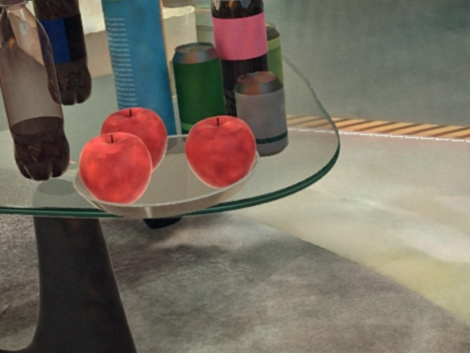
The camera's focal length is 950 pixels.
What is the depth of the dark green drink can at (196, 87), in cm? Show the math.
True span ≈ 5.6 cm
Opposite edges: (176, 90), (222, 84)
Apparent span = √((222 − 176)² + (90 − 84)²) = 46 px
Depth = focal length × true span ÷ apparent span = 950 × 5.6 ÷ 46 = 115.7 cm
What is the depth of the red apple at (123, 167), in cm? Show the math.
True span ≈ 7.5 cm
Opposite edges: (79, 167), (151, 167)
Apparent span = 151 − 79 = 72 px
Depth = focal length × true span ÷ apparent span = 950 × 7.5 ÷ 72 = 99.0 cm
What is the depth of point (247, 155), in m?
1.006
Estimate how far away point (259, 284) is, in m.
1.641
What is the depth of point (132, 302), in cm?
162.0
